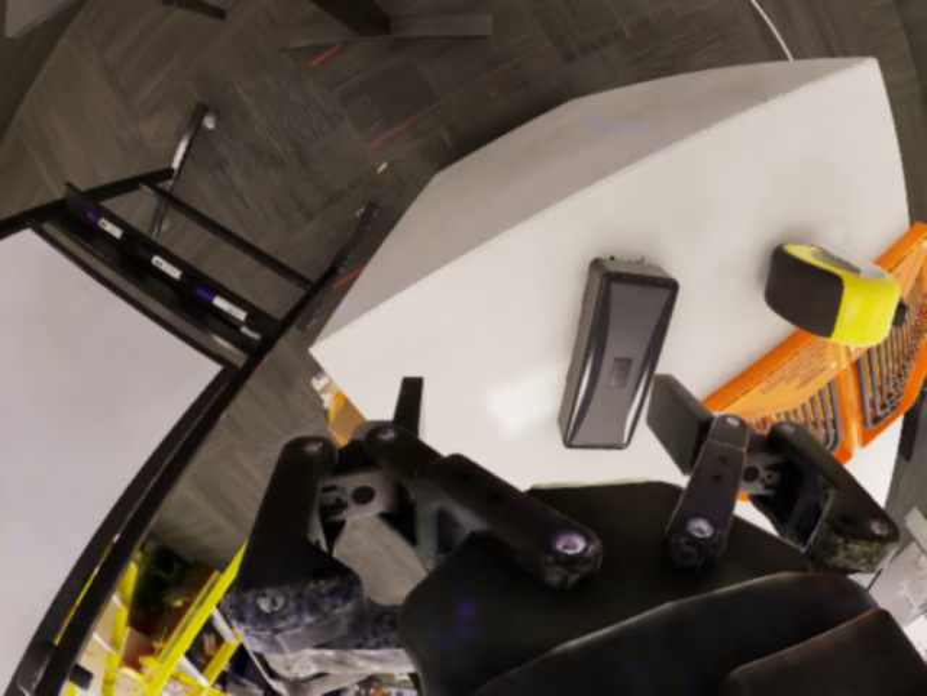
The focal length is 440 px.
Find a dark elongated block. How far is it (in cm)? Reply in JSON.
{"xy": [617, 399], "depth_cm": 26.2}
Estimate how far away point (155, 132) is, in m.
1.122
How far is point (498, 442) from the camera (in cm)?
31.5
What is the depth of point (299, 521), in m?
0.078
